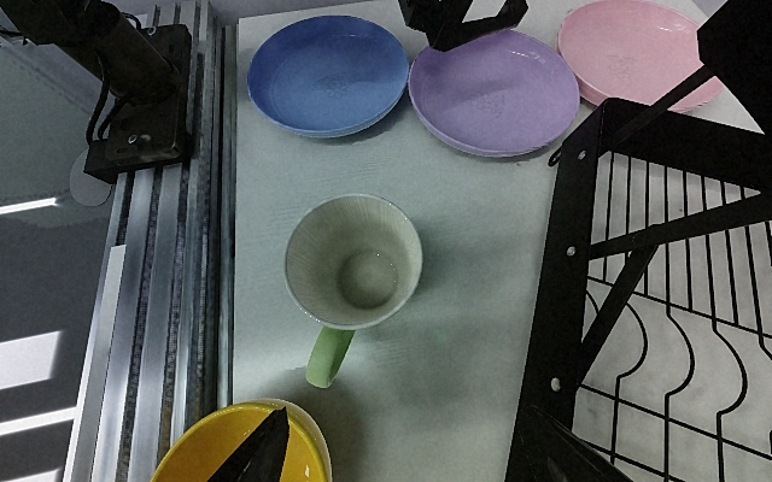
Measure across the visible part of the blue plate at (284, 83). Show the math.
Actual size: about 20.3 cm
Edge pixels: (247, 75), (408, 75)
Size in the image = 408 - 247 = 161 px
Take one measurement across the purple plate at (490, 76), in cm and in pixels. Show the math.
Actual size: about 19.6 cm
Edge pixels: (414, 110), (576, 80)
Size in the image = sqrt((576 - 414)^2 + (110 - 80)^2) = 165 px
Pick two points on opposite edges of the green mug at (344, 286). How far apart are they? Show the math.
Actual size: about 7.5 cm
Edge pixels: (289, 235), (382, 321)
Size in the image = sqrt((382 - 289)^2 + (321 - 235)^2) = 127 px
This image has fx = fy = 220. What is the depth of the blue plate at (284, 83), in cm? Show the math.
Depth = focal length * actual size / size in the image = 220 * 20.3 / 161 = 27.7 cm
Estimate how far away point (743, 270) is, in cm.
22.4
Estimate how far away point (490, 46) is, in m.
0.306
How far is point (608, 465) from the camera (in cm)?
6.1
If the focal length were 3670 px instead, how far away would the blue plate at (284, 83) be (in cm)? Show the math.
Depth = focal length * actual size / size in the image = 3670 * 20.3 / 161 = 462.7 cm
